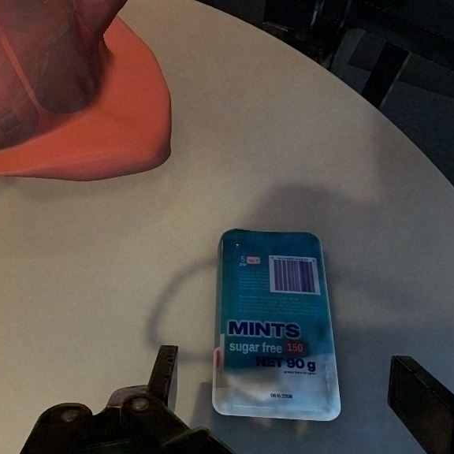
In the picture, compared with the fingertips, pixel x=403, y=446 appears lower.
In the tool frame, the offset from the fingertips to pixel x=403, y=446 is 7.2 cm right, 5.9 cm down and 2.3 cm forward.
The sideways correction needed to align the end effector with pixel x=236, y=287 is 1.6 cm left.
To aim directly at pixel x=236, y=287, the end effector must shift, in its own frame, up.
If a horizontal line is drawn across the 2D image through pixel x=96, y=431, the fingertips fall above it.
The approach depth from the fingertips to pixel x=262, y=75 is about 17.8 cm.
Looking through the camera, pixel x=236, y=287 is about 18.7 cm away.
